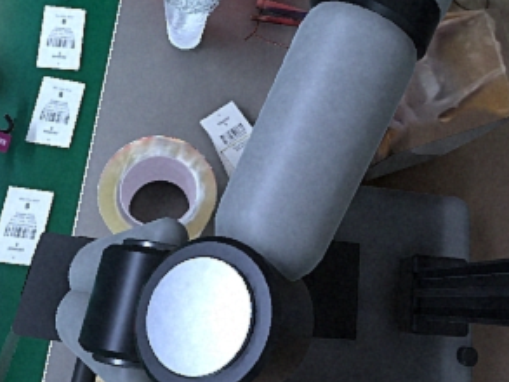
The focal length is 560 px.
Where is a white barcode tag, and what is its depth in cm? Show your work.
Location: (52, 129)
Edges: (47, 144), (63, 80)
Span in pixels = √((63 - 47)² + (144 - 80)²) = 66 px
True span ≈ 7.8 cm
Distance from the camera = focal length × true span / span in pixels = 560 × 7.8 / 66 = 66.2 cm
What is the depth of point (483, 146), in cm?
162.4
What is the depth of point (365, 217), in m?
1.26
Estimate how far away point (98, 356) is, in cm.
26.3
